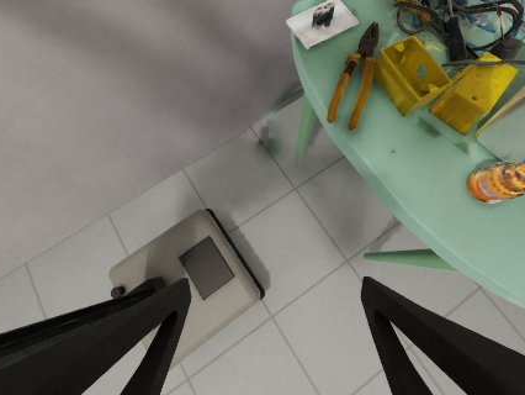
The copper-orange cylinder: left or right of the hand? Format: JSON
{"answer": "right"}
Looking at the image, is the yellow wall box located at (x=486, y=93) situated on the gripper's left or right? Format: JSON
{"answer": "right"}
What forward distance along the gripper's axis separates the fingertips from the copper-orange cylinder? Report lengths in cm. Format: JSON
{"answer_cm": 18.3}
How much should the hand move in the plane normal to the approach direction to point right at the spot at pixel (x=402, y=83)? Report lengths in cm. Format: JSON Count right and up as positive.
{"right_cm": 19.4, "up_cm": 13.9}
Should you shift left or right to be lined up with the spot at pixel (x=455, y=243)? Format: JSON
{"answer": "right"}
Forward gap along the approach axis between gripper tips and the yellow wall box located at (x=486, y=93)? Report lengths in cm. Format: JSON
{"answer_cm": 25.8}
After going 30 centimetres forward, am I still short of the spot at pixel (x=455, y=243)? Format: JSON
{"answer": false}
